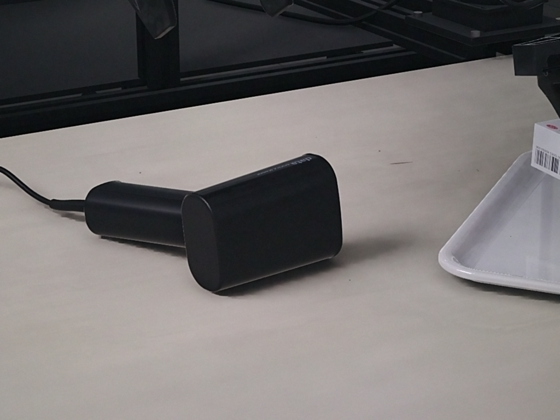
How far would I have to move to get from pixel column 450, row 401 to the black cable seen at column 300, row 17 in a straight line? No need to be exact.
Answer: 88 cm.
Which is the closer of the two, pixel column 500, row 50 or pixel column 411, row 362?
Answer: Pixel column 411, row 362.
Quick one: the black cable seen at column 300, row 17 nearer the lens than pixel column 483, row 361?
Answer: Nope.
